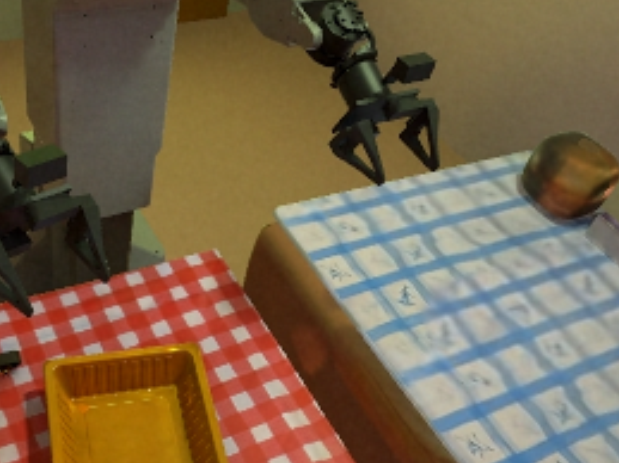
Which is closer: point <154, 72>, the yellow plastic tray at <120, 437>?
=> the yellow plastic tray at <120, 437>
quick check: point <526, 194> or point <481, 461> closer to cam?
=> point <481, 461>
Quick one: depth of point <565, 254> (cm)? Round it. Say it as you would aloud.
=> one hundred seventy-eight centimetres
